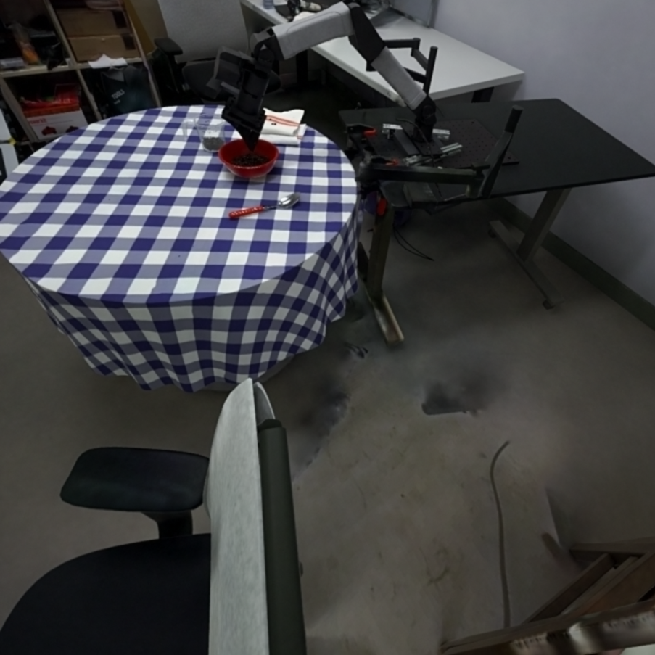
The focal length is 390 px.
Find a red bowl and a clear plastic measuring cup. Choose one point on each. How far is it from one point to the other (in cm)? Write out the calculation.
Red bowl: at (232, 149), depth ≈ 111.9 cm
Clear plastic measuring cup: at (209, 141), depth ≈ 113.5 cm
Difference across the image ≈ 8.0 cm
Depth difference = 113.5 − 111.9 = 1.6 cm
Straight-line distance = √(difference across the image² + depth difference²) = √(8.0² + 1.6²) = 8.2 cm
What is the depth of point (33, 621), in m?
0.619
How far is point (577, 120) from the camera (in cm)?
154.7
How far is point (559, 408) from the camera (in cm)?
152.1
